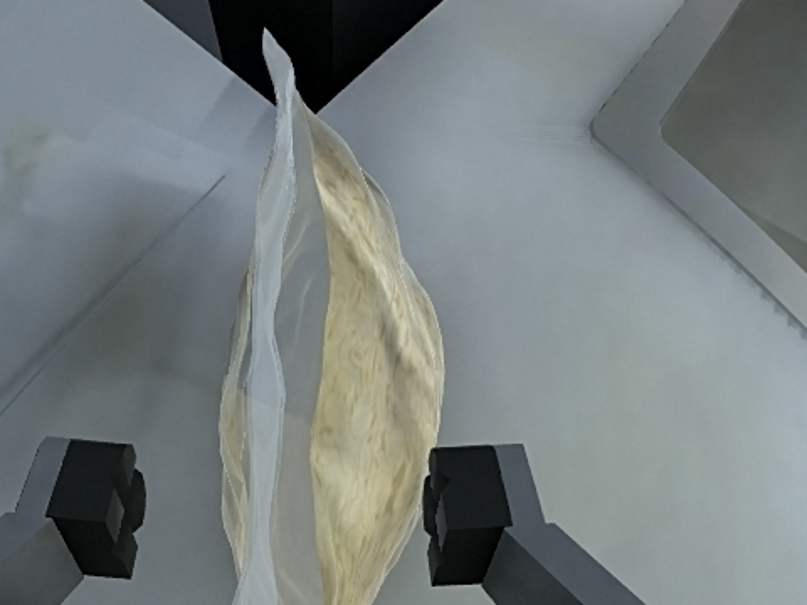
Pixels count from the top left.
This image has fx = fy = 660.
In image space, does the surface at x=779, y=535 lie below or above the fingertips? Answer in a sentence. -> The surface at x=779, y=535 appears below the fingertips in the picture.
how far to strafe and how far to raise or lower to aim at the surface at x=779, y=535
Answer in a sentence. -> You'd go 8.1 inches right and 5.4 inches down.
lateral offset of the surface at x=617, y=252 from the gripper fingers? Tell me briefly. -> Should be 5.2 inches right.
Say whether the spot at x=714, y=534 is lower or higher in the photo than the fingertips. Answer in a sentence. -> In the photo, the spot at x=714, y=534 appears lower than the fingertips.
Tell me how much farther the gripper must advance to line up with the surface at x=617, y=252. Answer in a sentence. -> The surface at x=617, y=252 is 5.9 inches ahead.
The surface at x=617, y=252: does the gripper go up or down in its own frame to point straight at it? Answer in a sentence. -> Move down.
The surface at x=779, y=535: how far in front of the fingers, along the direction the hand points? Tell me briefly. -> About 1.8 inches along the axis.
